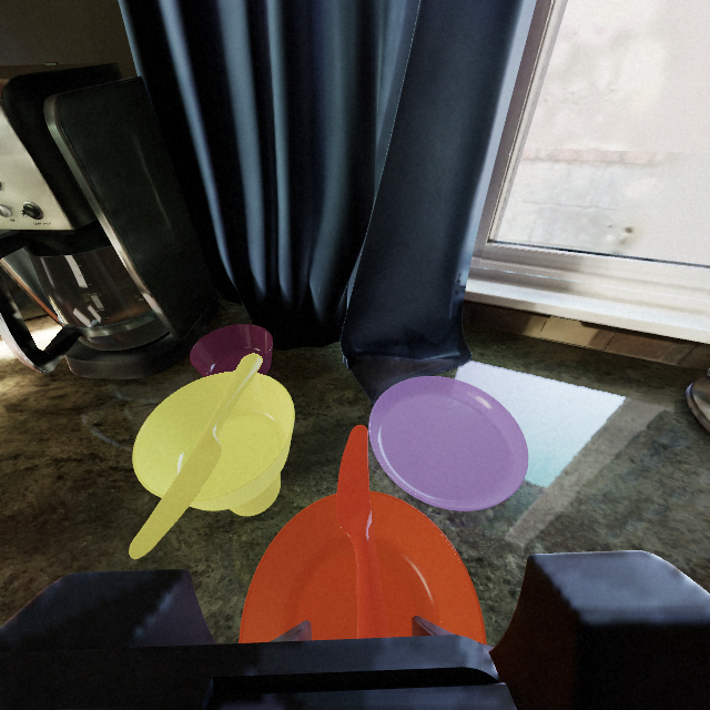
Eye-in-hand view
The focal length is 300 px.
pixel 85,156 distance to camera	320 millimeters
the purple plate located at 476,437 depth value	375 millimeters
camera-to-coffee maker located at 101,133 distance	337 millimeters
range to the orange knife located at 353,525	175 millimeters
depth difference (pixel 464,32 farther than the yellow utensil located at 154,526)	101 millimeters
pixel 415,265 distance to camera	383 millimeters
